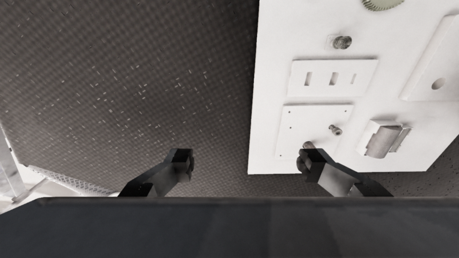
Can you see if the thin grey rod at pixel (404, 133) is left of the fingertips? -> no
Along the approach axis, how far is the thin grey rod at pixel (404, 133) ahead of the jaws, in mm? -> Approx. 132 mm.
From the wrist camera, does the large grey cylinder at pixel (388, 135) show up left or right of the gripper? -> I'd say right.
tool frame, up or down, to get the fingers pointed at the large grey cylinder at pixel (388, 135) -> It's down.
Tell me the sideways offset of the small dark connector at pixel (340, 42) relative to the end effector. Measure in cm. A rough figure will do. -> Close to 12 cm right.
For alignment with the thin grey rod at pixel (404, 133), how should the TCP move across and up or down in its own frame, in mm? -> It's 287 mm right and 59 mm down in the gripper's frame.
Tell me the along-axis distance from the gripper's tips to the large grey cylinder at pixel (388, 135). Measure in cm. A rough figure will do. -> It's 11 cm.
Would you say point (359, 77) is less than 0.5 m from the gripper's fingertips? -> yes
